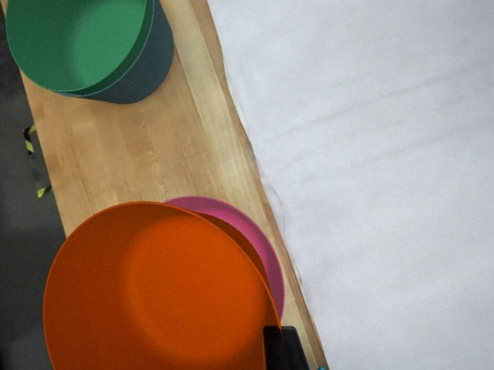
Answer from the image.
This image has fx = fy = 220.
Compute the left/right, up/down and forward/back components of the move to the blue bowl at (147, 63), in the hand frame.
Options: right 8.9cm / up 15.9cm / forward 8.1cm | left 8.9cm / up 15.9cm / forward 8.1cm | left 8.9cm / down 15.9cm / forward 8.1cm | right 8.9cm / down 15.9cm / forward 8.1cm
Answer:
left 8.9cm / up 15.9cm / forward 8.1cm
